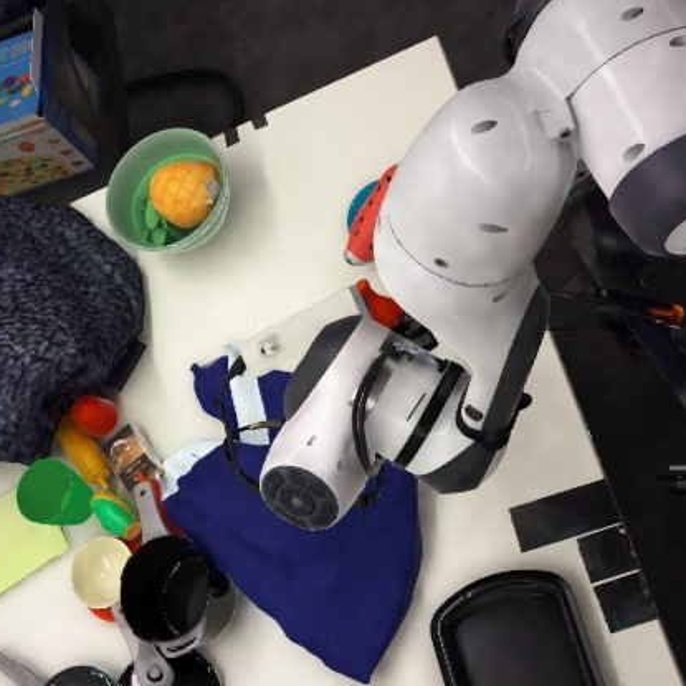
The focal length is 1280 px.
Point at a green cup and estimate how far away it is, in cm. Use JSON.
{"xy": [60, 504], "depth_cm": 158.4}
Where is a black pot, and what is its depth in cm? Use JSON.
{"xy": [202, 600], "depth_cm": 146.6}
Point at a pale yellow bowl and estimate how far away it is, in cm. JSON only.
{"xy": [101, 590], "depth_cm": 151.4}
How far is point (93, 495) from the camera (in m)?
1.538
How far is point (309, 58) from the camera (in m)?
2.652
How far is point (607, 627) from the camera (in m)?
1.287
